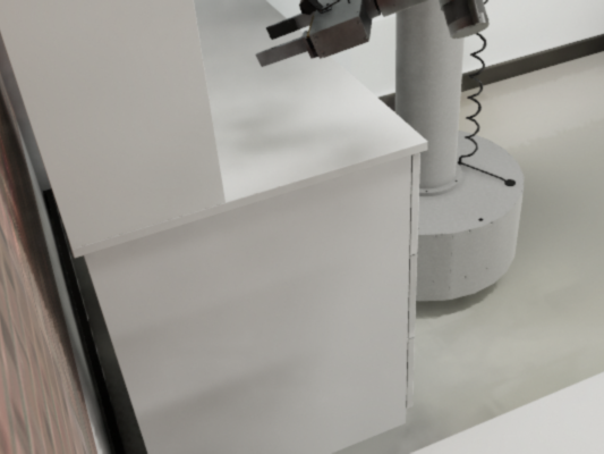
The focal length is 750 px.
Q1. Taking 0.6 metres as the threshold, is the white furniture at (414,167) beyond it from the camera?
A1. yes

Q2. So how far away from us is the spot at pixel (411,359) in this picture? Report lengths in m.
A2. ~1.59 metres

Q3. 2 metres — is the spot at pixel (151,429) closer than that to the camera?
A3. yes

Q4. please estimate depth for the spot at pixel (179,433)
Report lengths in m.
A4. ~1.43 metres

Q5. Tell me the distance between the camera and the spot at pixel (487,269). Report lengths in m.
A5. ~1.92 metres

